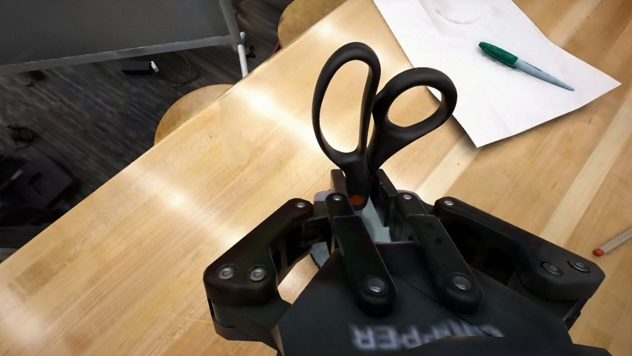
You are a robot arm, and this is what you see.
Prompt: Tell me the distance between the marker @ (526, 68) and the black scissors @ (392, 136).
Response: 33.6 cm

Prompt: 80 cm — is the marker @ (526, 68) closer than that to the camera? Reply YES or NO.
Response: YES

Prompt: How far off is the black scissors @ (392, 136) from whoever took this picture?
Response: 13.7 cm

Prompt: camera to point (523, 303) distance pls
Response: 7.5 cm

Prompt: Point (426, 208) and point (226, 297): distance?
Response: 9.8 cm

